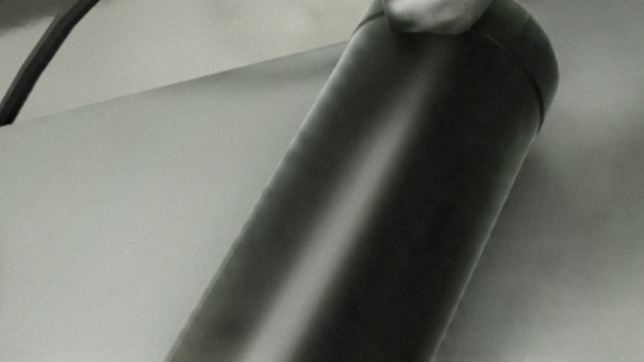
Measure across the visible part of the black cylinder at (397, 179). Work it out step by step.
Real span ≈ 3.8 cm
Opposite edges: (300, 125), (491, 231)
Span in pixels = √((491 − 300)² + (231 − 125)²) = 218 px
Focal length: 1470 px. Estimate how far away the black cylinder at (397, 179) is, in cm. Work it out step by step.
Depth = focal length × real span ÷ span in pixels = 1470 × 3.8 ÷ 218 = 25.6 cm
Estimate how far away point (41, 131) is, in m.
0.30
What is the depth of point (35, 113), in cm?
140.0
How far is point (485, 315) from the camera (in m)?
0.27
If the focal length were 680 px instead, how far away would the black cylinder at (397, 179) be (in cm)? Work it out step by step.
Depth = focal length × real span ÷ span in pixels = 680 × 3.8 ÷ 218 = 11.9 cm
